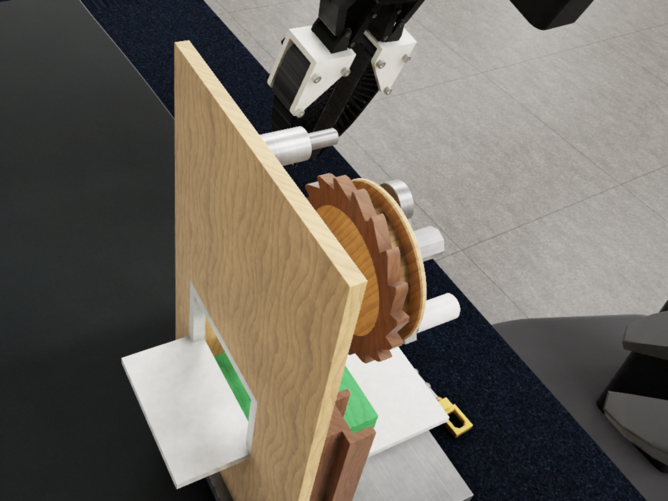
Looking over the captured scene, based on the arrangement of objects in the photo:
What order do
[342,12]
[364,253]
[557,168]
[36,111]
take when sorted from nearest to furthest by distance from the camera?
1. [364,253]
2. [342,12]
3. [36,111]
4. [557,168]

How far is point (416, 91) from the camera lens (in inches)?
89.51

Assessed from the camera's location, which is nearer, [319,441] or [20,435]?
[319,441]

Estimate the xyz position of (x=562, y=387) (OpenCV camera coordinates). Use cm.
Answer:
(37.5, 22.4, 122.1)

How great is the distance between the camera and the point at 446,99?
2268mm

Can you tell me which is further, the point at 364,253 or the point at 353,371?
the point at 353,371

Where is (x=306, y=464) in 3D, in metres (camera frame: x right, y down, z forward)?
(-0.013, 0.103, 0.360)

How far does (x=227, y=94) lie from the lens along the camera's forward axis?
0.341 metres

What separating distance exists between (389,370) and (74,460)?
0.803 ft

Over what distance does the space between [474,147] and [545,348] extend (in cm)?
95.5

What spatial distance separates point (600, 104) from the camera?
237.9cm

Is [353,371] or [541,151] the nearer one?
[353,371]

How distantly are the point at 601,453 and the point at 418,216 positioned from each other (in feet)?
4.241

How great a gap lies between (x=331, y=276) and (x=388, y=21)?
1.075ft

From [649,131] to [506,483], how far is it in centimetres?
201.1

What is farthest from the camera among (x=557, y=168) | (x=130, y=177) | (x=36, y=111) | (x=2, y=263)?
(x=557, y=168)

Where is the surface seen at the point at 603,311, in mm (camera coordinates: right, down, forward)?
(625, 142, 1731)

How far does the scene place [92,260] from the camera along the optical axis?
2.168ft

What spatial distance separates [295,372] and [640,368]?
904 millimetres

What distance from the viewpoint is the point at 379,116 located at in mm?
2152

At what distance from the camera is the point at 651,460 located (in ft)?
3.742

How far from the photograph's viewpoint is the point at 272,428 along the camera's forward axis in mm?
392

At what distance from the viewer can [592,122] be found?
7.542ft
